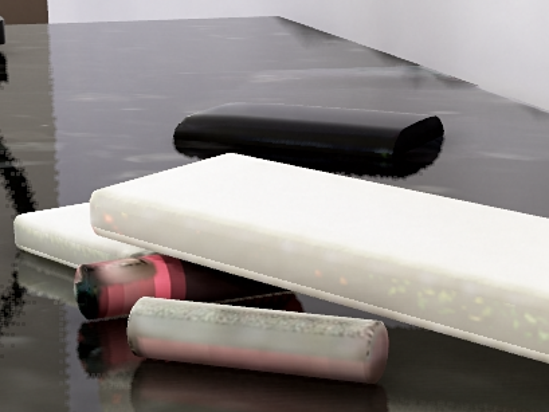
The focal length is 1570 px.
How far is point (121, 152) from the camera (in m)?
0.45
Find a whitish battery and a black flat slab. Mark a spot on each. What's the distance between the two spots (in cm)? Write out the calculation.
Whitish battery: pixel (348, 346), depth ~ 25.1 cm
Black flat slab: pixel (332, 124), depth ~ 45.2 cm
Gap in the image plane ~ 5.8 cm
Depth gap = 45.2 - 25.1 = 20.1 cm
Total distance = sqrt(gap in the image plane**2 + depth gap**2) = sqrt(5.8**2 + 20.1**2) = 20.9 cm
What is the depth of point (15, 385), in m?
0.26
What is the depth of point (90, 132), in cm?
47.9
